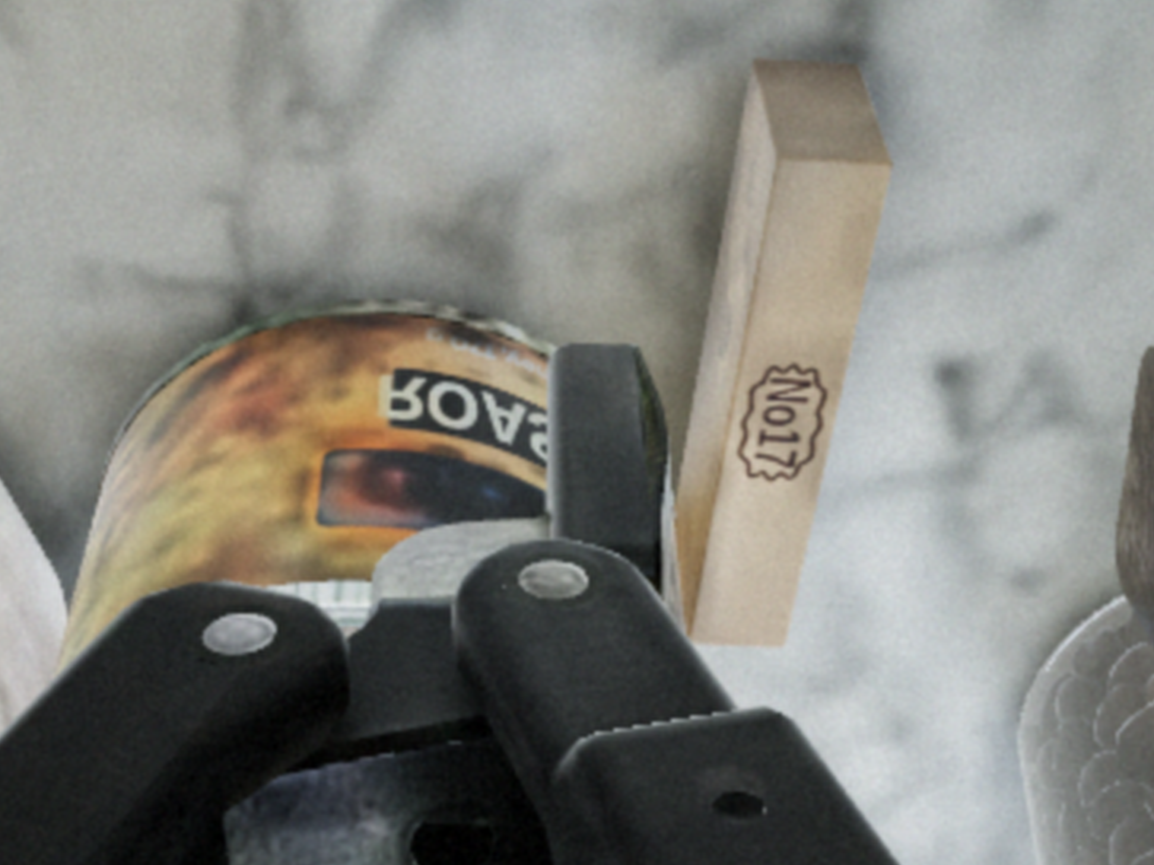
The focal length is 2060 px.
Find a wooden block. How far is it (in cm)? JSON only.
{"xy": [802, 246], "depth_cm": 24.5}
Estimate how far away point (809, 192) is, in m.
0.24
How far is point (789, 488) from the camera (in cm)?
26.5
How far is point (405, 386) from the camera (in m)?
0.26
